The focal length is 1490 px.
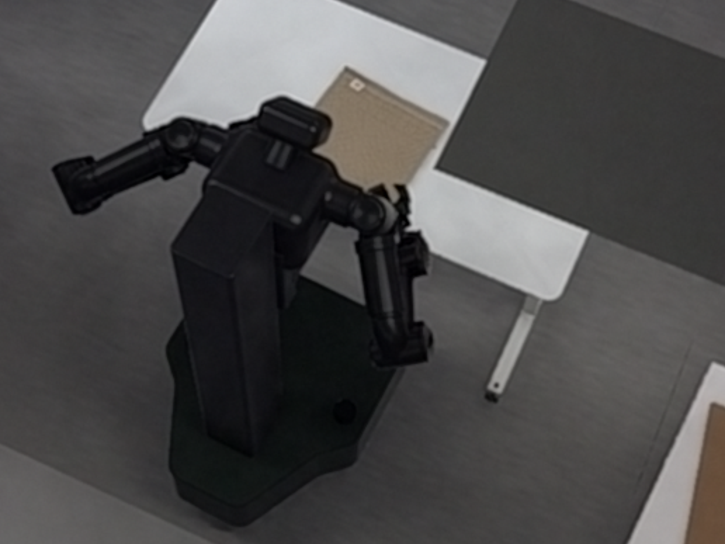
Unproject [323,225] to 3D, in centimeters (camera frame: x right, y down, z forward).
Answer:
(-8.6, -10.3, 333.3)

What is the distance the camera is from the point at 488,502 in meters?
4.37

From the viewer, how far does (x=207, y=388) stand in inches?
146.75

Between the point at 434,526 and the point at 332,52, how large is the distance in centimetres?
138.7

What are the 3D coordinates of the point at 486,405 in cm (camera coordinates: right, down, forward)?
(37.4, 40.1, 449.8)

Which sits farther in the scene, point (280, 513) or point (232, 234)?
point (280, 513)

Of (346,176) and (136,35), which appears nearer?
(346,176)

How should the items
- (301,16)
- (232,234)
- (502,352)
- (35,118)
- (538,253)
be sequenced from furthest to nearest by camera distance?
(35,118)
(502,352)
(301,16)
(538,253)
(232,234)

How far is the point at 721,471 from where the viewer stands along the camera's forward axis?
4315 millimetres

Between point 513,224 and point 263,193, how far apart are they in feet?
2.99

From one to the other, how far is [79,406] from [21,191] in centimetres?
76.6

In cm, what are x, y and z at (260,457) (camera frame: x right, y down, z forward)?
(-27.5, 50.1, 407.1)

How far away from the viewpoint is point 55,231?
4.72m

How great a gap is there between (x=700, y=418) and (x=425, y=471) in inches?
32.57

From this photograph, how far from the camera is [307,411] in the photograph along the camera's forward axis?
4131 mm

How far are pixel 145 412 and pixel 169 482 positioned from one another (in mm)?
231

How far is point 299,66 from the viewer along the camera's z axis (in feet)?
13.35

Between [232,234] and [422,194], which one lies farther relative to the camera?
[422,194]

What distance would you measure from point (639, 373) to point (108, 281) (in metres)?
1.66

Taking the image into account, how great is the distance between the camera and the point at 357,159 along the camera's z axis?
3.94 metres

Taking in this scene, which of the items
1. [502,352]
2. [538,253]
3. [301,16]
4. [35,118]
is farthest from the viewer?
[35,118]

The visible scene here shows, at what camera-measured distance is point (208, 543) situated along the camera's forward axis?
4292 mm

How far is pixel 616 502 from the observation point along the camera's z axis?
14.355 feet
